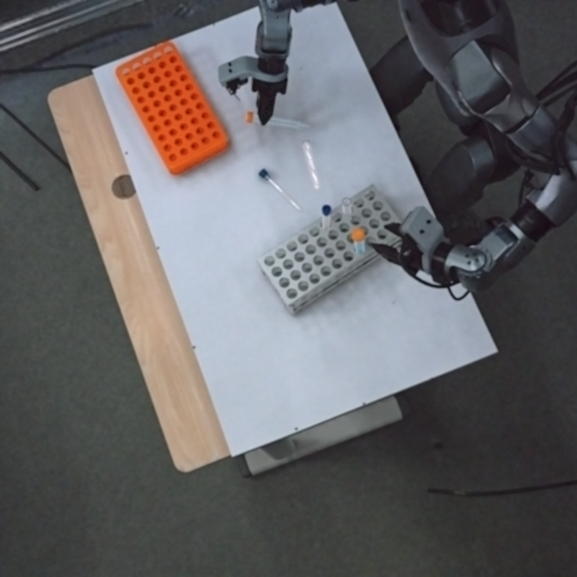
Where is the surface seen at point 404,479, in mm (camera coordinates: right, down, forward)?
(277, 458, 2200)

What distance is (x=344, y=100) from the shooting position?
1732 millimetres

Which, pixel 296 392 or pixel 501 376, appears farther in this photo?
pixel 501 376

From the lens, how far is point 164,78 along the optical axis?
1.72m

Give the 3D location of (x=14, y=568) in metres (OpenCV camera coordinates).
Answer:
(-0.665, 0.680, 2.235)

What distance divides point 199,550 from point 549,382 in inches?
36.79

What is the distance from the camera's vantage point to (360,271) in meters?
1.64

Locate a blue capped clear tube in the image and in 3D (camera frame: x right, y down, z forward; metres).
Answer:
(284,196), at (-0.007, -0.168, 1.681)

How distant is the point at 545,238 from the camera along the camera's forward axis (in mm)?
2315

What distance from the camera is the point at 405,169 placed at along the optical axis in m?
1.69

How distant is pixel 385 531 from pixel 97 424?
75.6 centimetres

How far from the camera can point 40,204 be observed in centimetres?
246.9

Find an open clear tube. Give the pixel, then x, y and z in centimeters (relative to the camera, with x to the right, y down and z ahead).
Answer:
[314, 181], at (4.8, -19.6, 168.1)

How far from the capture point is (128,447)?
228.3cm

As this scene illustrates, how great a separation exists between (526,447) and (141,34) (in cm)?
151.1

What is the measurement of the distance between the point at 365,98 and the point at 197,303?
1.639 feet

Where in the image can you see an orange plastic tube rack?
(185,120)

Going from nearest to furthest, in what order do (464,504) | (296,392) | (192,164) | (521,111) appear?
1. (521,111)
2. (296,392)
3. (192,164)
4. (464,504)

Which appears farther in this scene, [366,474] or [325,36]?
[366,474]

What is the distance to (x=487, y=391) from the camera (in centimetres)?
223.4
